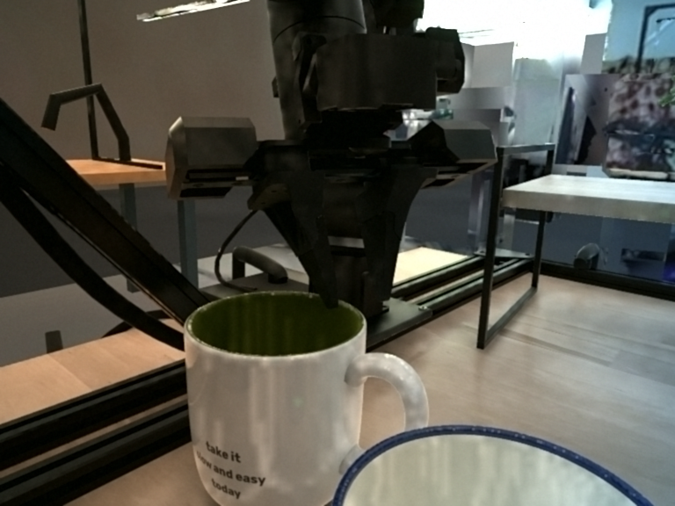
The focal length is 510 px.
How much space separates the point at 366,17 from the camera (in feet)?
1.68

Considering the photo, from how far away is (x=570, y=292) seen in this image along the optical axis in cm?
64.9

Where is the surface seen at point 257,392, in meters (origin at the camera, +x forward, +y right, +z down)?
(0.232, -0.037, 0.064)

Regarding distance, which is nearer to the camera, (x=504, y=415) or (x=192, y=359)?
(x=192, y=359)

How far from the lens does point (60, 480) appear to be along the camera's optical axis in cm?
26.4

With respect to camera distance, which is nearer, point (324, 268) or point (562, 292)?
point (324, 268)

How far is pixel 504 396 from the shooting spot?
0.39 metres

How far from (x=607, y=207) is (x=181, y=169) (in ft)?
1.08

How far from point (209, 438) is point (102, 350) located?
0.830ft

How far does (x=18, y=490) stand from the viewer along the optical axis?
25.2 cm

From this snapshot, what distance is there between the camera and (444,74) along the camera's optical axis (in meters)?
0.23

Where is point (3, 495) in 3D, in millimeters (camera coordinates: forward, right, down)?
(248, -163, 119)

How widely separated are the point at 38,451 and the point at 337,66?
0.932 feet

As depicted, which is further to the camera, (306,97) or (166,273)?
(166,273)

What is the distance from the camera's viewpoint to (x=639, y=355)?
47.1 cm

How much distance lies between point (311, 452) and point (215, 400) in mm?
53

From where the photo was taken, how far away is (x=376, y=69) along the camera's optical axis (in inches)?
8.59
